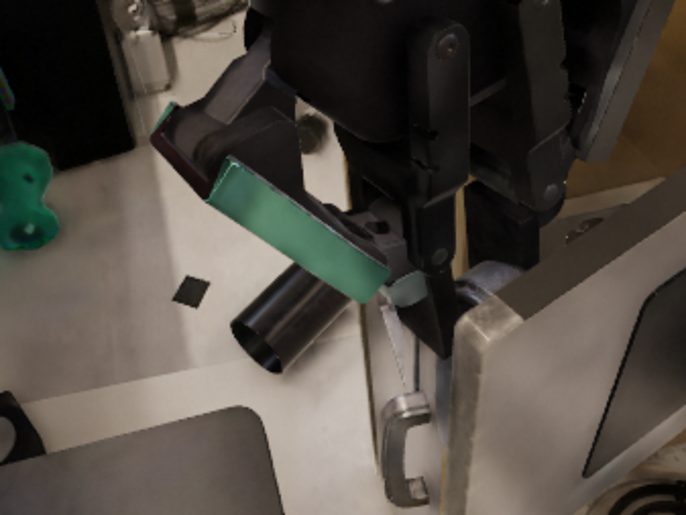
**Question:** What's the camera's distance to pixel (674, 412)?
**Answer:** approximately 31.1 centimeters

**Question:** Which of these two is further from the camera: the black cylinder located at (288, 298), pixel (416, 365)?
**Answer:** the black cylinder located at (288, 298)

**Question:** Straight-line distance, pixel (674, 412) to the black cylinder located at (288, 298)?
**Answer:** approximately 95.2 centimeters

**Question:** I'd like the distance from the camera to pixel (131, 412).
**Answer:** approximately 125.8 centimeters

**Question:** Compare the depth of pixel (204, 345) and pixel (465, 143). Which is farther?
**Answer:** pixel (204, 345)

**Question:** Which is farther from the spot the photo was taken from, pixel (279, 320) or pixel (503, 402)?
**Answer:** pixel (279, 320)

**Question:** In three-dimensional space, how far apart are pixel (279, 320) and pixel (131, 412)?
**Answer:** approximately 28.3 centimeters

